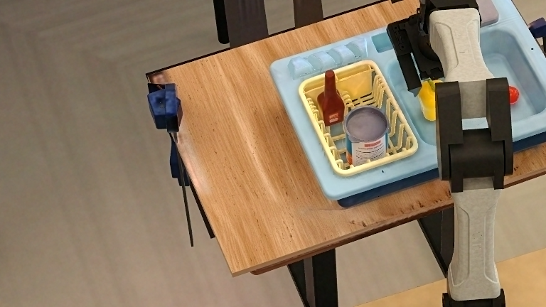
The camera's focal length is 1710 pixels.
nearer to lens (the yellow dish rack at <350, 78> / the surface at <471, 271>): The surface at <471, 271>
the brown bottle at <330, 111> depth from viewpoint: 2.53 m
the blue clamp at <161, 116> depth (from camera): 2.58 m
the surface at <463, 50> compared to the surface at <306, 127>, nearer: The surface at <463, 50>
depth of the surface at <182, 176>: 2.68 m
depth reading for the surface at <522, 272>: 2.49 m
